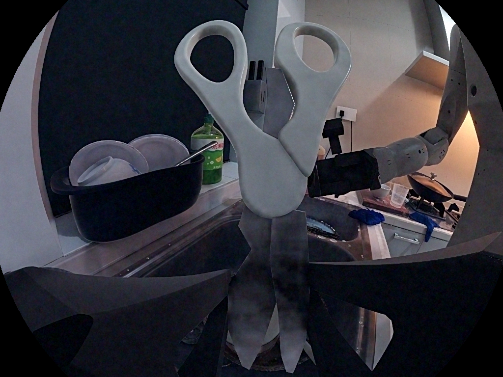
Prompt: left or right for the black dish container @ 139,204
Response: left

Prompt: To point directly at the black dish container @ 139,204, which way does the arm need to shift in the wrist camera view, upward or downward?
Response: up

Prompt: Along the gripper's forward direction, how far do the fingertips have left to the black dish container @ 139,204?
Response: 8 inches

